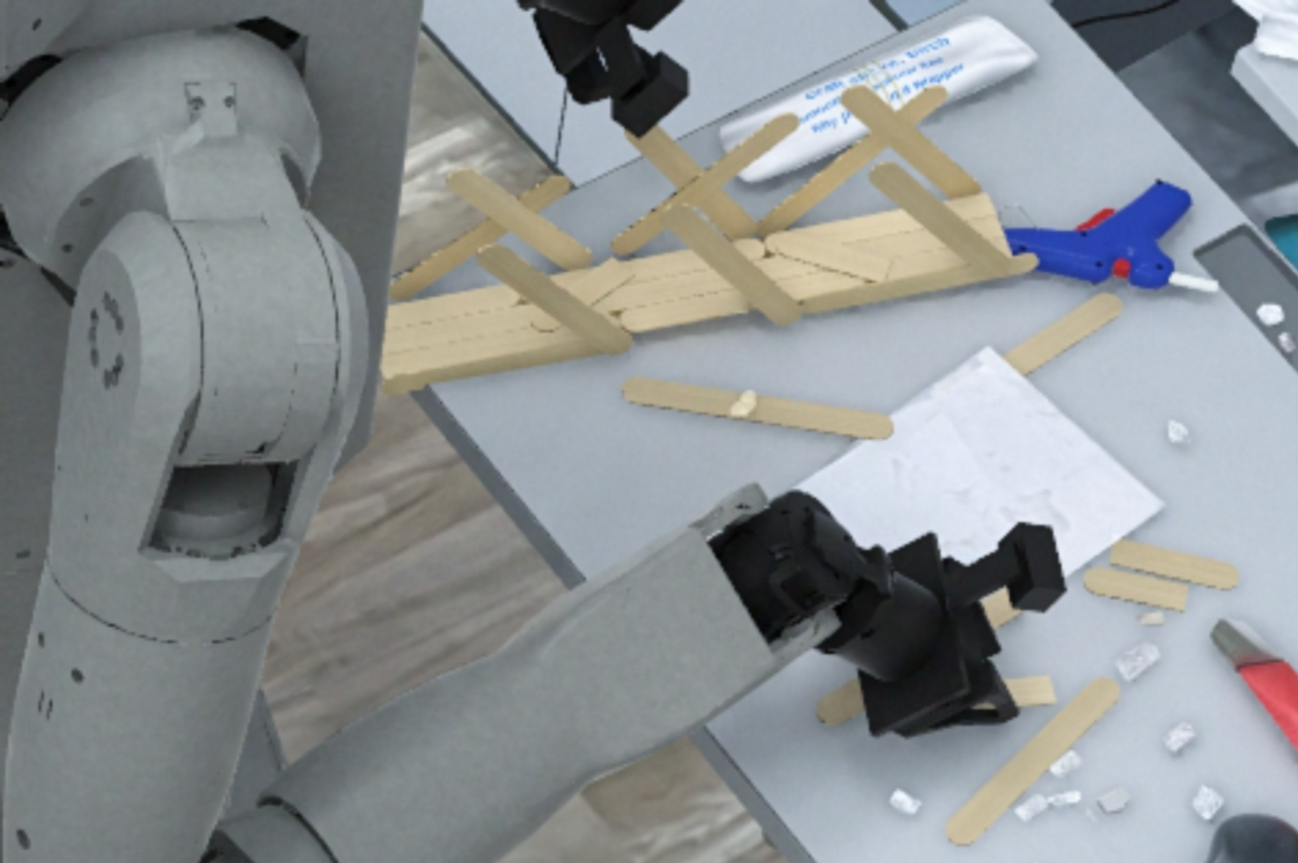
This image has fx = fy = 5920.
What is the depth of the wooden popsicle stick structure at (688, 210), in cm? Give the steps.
Real size ≈ 11.1 cm
Edges: (675, 143), (709, 318)
Size in pixels = sqrt((709 - 675)^2 + (318 - 143)^2) = 178 px
Depth = focal length * real size / size in pixels = 5920 * 11.1 / 178 = 369.2 cm
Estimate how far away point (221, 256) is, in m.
2.735
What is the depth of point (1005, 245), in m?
3.564
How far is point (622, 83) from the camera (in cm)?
338.9
